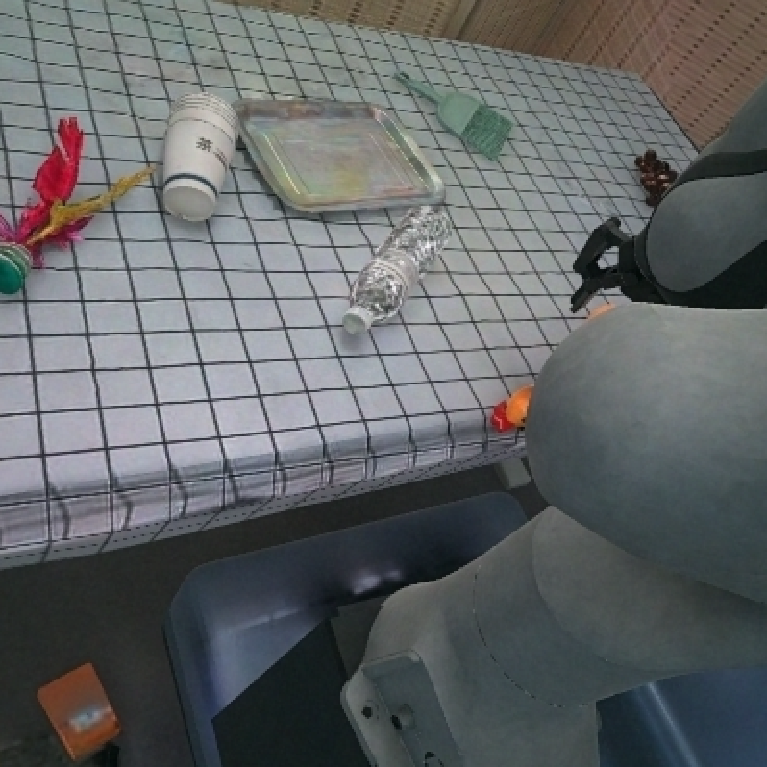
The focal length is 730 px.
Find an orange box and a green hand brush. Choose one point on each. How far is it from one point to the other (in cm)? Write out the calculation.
Orange box: at (68, 706), depth ≈ 110.9 cm
Green hand brush: at (454, 108), depth ≈ 107.9 cm
Gap across the image ≈ 106.6 cm
Depth gap = 110.9 − 107.9 = 3.0 cm
Straight-line distance = √(gap across the image² + depth gap²) = √(106.6² + 3.0²) = 106.6 cm
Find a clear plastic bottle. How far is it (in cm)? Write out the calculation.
Location: (421, 231)
Opposite edges: (379, 246), (422, 279)
Size in the image = √((422 − 379)² + (279 − 246)²) = 54 px
Actual size ≈ 5.9 cm
Depth = focal length × actual size ÷ size in the image = 730 × 5.9 ÷ 54 = 79.8 cm
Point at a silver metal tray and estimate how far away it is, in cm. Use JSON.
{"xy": [312, 175], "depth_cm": 87.6}
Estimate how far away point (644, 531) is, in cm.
28.5
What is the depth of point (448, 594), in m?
0.498
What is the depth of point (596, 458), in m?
0.278
